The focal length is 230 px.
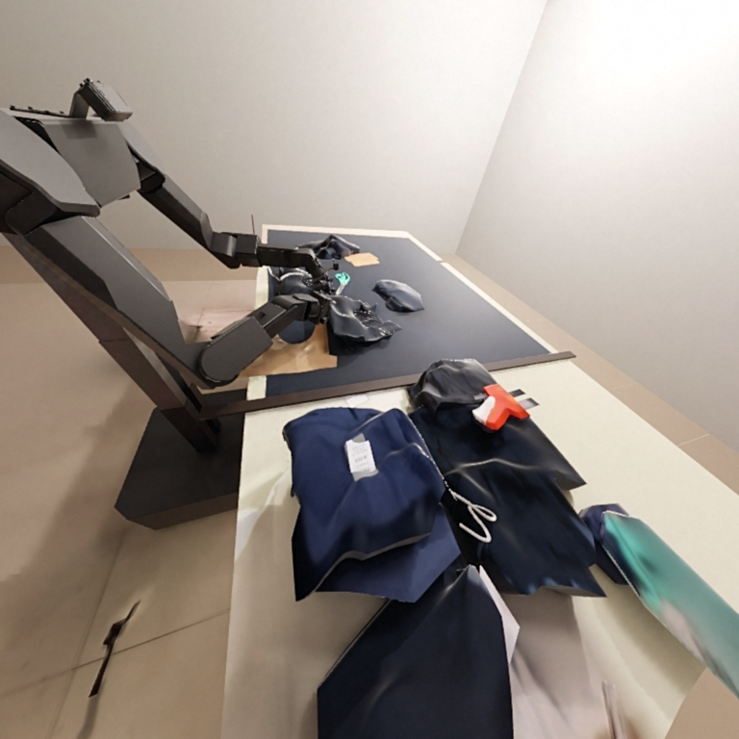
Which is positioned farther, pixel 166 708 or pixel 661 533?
pixel 166 708

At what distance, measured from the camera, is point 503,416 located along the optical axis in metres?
0.588

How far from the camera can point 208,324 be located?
2137 mm

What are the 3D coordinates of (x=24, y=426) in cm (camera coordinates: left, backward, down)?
(198.2, -131.5, 32.9)

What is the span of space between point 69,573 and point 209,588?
567mm

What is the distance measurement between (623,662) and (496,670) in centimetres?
31.7

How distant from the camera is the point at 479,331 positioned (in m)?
1.050

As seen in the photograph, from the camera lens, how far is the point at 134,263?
0.400 metres

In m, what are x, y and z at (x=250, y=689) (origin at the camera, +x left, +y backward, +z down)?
(0.166, -0.321, 0.448)

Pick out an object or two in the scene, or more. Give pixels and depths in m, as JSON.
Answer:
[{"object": "black garment", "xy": [467, 381], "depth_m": 0.666}, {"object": "teal cloth", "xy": [674, 592], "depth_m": 0.396}, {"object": "navy garment", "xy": [377, 472], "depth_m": 0.368}, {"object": "long brown bar", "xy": [313, 397], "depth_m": 0.667}]

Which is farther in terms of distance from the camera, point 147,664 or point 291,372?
point 147,664

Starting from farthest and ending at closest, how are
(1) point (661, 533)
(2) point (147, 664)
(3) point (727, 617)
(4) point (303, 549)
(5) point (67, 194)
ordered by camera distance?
(2) point (147, 664), (1) point (661, 533), (3) point (727, 617), (5) point (67, 194), (4) point (303, 549)

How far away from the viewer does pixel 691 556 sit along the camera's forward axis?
0.504 m

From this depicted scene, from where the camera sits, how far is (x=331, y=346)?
2.794 feet

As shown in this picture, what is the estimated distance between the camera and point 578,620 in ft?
1.347

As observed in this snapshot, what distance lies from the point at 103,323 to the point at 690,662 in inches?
55.48

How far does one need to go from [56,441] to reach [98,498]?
511mm

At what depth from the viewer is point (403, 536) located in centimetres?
31.4
